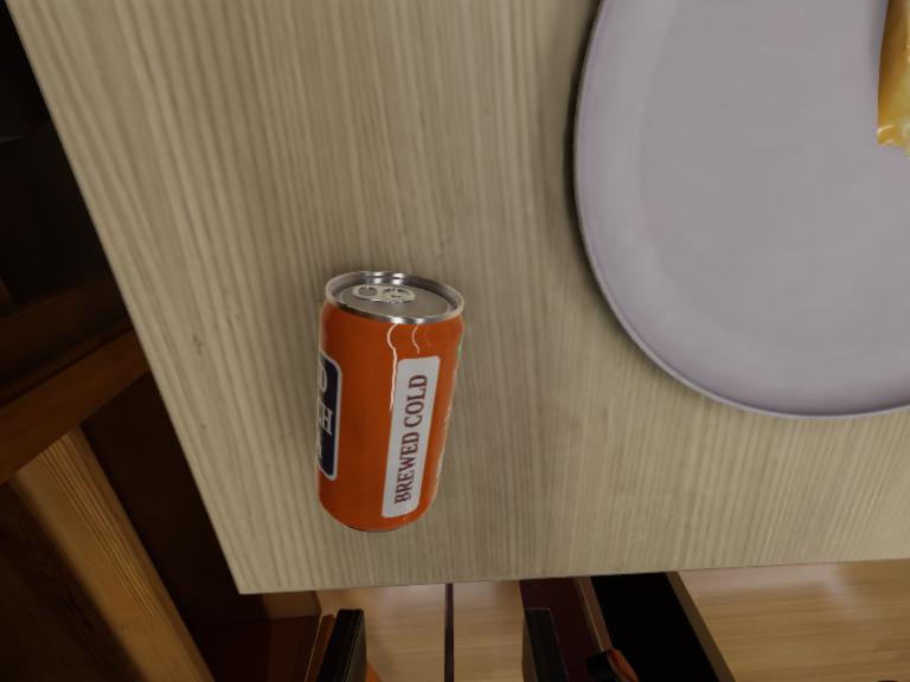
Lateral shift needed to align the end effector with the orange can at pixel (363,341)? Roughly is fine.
3 centimeters left.

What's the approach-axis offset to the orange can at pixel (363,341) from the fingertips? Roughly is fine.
4 centimeters.

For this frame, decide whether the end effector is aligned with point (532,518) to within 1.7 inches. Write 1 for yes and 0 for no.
0

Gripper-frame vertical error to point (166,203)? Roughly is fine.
13 centimeters up.

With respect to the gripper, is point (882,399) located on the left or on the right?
Right.

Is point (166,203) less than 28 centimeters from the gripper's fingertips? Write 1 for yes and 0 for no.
1

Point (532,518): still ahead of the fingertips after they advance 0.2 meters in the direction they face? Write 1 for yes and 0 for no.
0

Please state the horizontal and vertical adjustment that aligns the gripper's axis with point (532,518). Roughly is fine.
5 centimeters right; 4 centimeters down.

